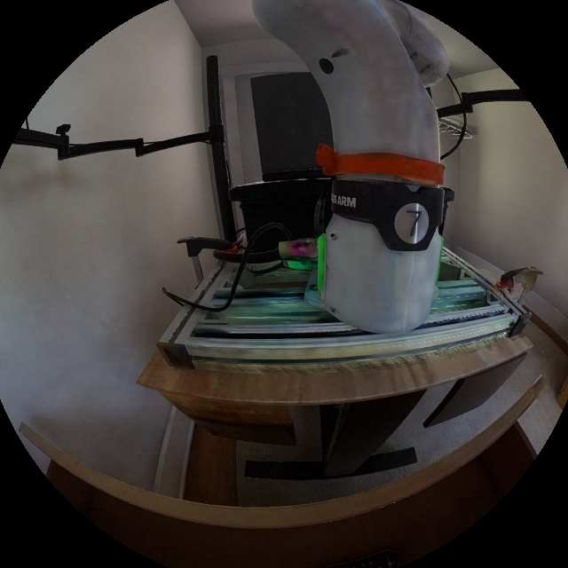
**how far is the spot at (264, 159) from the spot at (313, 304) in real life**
0.361 m

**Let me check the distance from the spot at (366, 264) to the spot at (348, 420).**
0.194 m

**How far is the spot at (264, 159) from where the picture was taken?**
0.419 m

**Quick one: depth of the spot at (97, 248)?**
0.427 m

